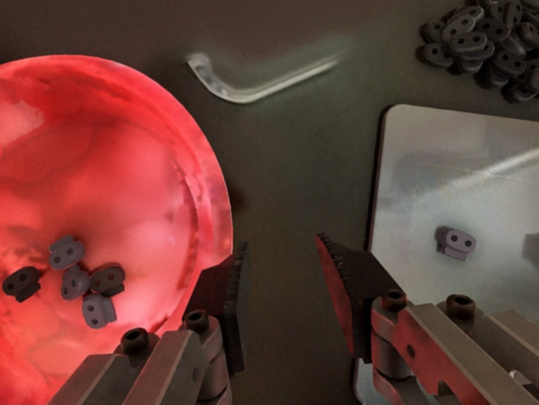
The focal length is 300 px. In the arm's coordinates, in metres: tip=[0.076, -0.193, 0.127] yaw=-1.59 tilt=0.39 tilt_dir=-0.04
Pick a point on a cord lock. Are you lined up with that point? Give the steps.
Cord lock: pixel (72, 250)
Going straight down, the gripper lands at: (279, 246)
Error right in the picture ≈ -0.133 m
Error up in the picture ≈ 0.011 m
Picture right, in the arm's axes = (cos(yaw), sin(yaw)) = (cos(-1.59), sin(-1.59)) = (-0.019, -1.000)
Picture up, in the arm's axes = (-sin(yaw), cos(yaw)) = (1.000, -0.019)
Move = error right × picture right + error up × picture up = -0.133 × (-0.019, -1.000) + 0.011 × (1.000, -0.019) = (0.014, 0.133) m
Target = tip + move = (0.076, -0.193) + (0.014, 0.133) = (0.090, -0.060) m
Distance to move = √(0.014² + 0.133²) = 0.134 m
Lined up (within 0.02 m)? 0.134 ≥ 0.02, so no
